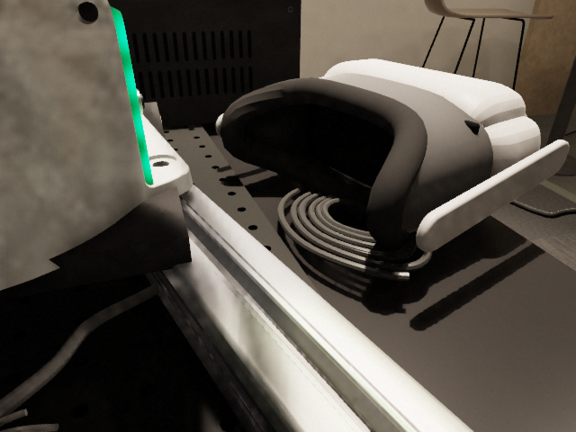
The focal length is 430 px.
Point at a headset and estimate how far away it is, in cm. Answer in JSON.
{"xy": [423, 161], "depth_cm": 21.8}
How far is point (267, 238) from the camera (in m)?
0.27
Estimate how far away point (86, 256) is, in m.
0.16
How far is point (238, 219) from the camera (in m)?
0.28
